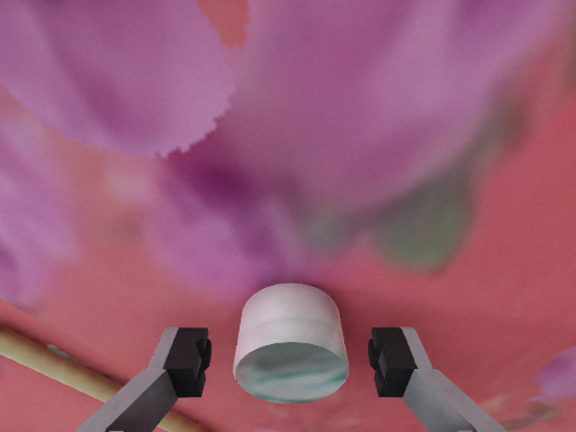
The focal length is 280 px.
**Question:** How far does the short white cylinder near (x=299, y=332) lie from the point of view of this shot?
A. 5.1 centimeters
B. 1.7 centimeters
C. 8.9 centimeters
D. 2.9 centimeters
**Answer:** C. 8.9 centimeters

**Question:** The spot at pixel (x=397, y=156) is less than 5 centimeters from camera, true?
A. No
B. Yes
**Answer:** A. No

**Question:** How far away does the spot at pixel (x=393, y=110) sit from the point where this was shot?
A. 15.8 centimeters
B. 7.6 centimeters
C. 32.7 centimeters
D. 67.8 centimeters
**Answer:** B. 7.6 centimeters

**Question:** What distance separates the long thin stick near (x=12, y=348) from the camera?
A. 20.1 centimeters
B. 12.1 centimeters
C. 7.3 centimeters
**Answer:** B. 12.1 centimeters

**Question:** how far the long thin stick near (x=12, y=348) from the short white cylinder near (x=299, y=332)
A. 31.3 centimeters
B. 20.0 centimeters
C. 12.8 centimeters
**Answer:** C. 12.8 centimeters

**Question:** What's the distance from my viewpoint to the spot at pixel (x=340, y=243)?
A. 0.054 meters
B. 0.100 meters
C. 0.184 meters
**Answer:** B. 0.100 meters

